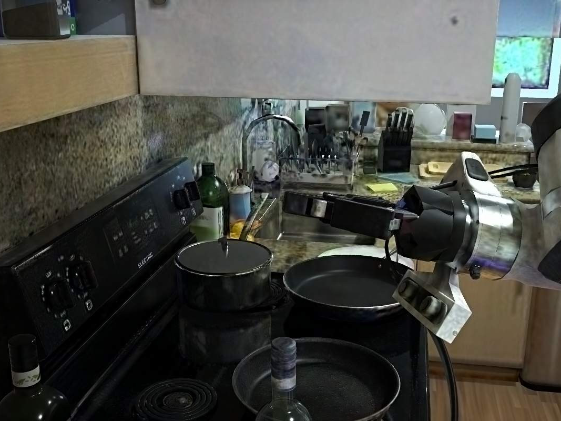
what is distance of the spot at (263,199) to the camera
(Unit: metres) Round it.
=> 1.7 m.
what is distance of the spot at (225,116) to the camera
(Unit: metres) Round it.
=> 2.2 m.
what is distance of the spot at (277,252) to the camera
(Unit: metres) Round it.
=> 2.0 m.
